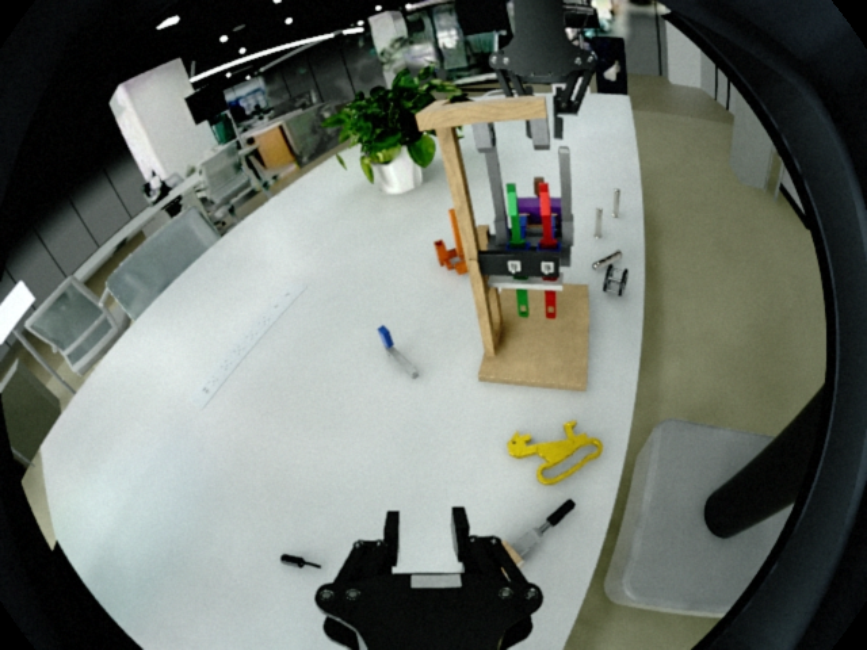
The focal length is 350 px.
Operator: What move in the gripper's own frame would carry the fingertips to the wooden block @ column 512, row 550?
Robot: 2.8 inches to the right, 3.3 inches down and 2.0 inches forward, relative to the hand.
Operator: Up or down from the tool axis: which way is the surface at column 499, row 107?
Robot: For pointing at the surface at column 499, row 107, the required vertical shift in gripper coordinates is up.
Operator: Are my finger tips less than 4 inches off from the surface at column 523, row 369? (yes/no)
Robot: No.
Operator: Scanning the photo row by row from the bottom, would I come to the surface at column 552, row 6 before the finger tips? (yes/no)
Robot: No.
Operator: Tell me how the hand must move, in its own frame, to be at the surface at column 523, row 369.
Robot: The fingertips will meet the surface at column 523, row 369 after a gripper-frame move of 4.5 inches to the right, 1.2 inches up and 8.4 inches forward.
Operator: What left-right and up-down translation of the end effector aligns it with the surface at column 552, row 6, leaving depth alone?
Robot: Jog 4.1 inches to the right and 14.4 inches up.
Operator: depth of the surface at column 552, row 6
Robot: Depth: 7.7 inches.
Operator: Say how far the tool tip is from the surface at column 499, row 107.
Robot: I estimate 9.7 inches.
